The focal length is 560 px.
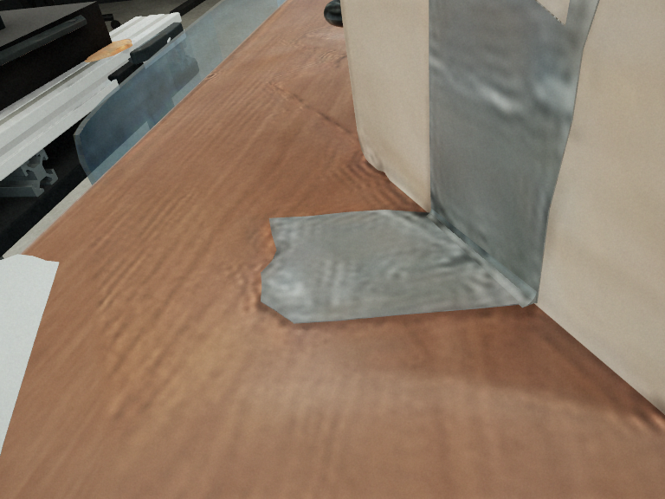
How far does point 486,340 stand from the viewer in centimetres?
12.5

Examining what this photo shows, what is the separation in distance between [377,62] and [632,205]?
3.63 inches

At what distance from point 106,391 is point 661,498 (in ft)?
0.371

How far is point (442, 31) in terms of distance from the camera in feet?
0.412

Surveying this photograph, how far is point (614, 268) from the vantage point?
10.2 centimetres

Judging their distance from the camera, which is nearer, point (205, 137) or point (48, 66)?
point (205, 137)

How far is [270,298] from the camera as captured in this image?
14.4cm

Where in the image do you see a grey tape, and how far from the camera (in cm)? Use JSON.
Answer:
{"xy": [477, 121], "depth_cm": 12.5}

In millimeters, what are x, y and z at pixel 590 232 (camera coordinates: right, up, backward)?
(49, 3, -104)

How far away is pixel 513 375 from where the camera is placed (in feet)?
0.380

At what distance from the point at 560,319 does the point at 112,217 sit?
0.484 ft

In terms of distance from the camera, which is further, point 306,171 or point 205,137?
point 205,137

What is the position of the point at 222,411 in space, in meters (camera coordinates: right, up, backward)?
(-0.024, -0.035, -0.119)

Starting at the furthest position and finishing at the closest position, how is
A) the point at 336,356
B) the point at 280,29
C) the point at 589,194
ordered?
1. the point at 280,29
2. the point at 336,356
3. the point at 589,194

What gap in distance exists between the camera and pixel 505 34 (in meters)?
0.106

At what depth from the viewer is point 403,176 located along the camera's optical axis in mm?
174

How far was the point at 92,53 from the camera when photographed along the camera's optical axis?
34.6cm

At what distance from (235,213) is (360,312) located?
0.224ft
